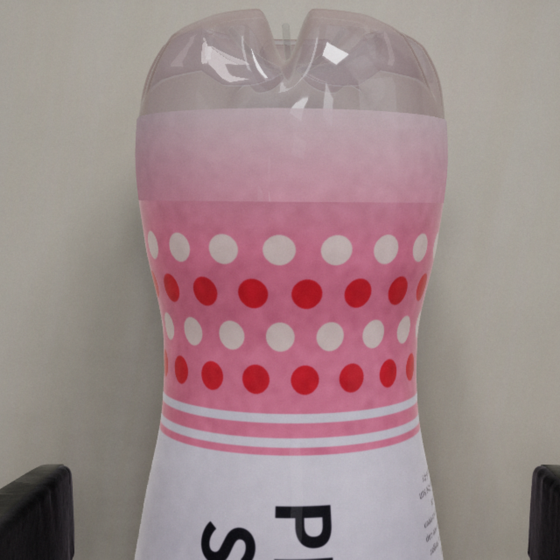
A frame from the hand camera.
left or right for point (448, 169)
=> Right.
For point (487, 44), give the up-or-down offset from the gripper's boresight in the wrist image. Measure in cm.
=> Up: 9.9 cm.
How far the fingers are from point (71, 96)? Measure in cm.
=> About 12.8 cm.
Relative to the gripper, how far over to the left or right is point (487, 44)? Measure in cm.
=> Right: 4.8 cm.
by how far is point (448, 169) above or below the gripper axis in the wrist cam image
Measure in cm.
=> Up: 6.7 cm.
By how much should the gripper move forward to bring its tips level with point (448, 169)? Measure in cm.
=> About 6.5 cm.
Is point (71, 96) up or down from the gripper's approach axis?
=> Up.
